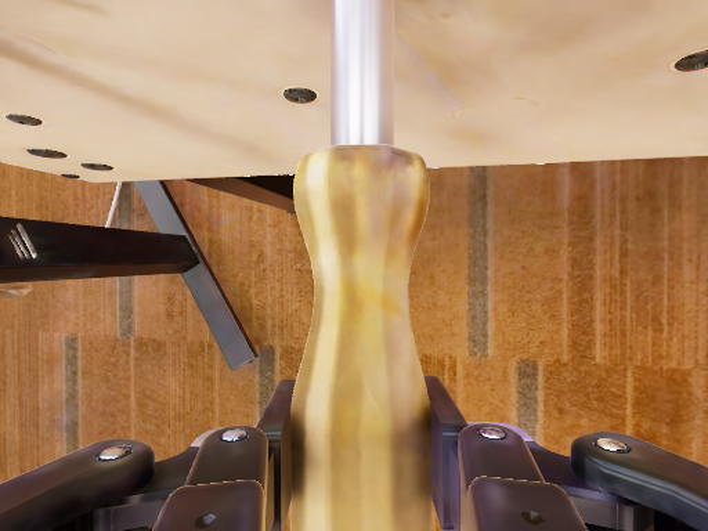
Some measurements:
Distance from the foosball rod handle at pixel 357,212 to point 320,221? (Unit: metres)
0.009 m.
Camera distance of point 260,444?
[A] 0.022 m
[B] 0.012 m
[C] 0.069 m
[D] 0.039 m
C
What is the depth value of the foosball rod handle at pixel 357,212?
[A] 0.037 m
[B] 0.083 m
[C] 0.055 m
B
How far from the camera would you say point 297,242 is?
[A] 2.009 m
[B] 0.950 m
B
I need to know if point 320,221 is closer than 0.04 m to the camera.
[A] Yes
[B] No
B
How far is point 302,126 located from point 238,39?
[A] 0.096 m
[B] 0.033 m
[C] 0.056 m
A
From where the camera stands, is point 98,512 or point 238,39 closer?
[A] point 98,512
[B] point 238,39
A
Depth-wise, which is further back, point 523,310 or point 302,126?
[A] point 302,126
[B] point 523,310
B
